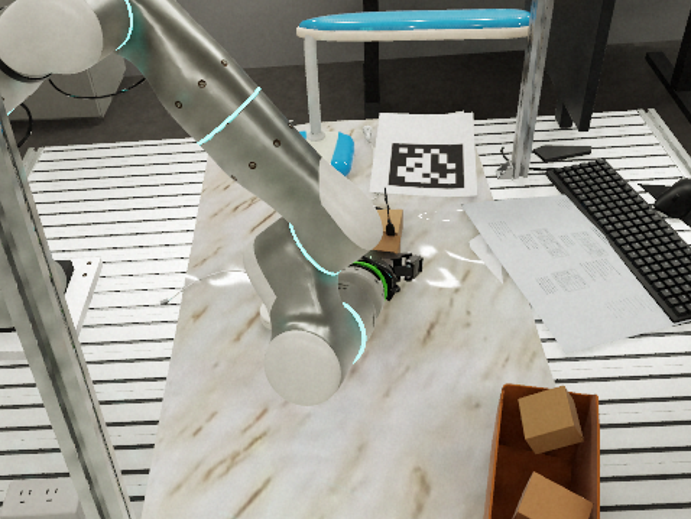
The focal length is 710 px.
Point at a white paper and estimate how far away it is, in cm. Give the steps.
Pixel: (447, 156)
Edges: (374, 154), (475, 154)
Size in pixels = 475 − 374 = 101 px
Real size ≈ 21.9 cm
Depth = focal length × real size ÷ size in pixels = 710 × 21.9 ÷ 101 = 154.0 cm
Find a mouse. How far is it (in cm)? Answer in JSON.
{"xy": [671, 201], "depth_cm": 135.6}
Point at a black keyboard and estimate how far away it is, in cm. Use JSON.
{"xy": [628, 224], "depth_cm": 132.1}
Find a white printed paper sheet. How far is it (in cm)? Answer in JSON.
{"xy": [578, 272], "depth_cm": 124.4}
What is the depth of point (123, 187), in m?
1.569
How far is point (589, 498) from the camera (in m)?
0.828
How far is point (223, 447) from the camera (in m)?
1.034
